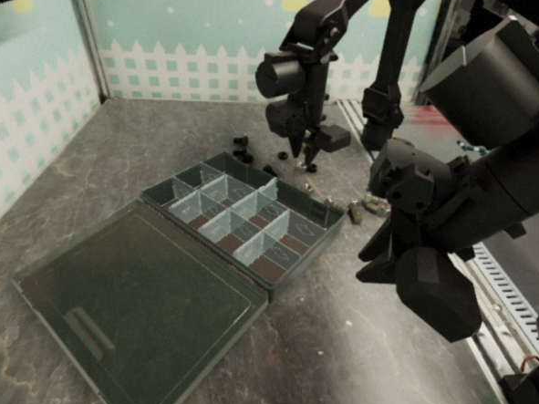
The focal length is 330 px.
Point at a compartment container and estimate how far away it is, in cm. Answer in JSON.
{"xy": [240, 223], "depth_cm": 52.7}
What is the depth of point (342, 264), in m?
0.527
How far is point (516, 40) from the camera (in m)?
0.200
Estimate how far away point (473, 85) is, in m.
0.205
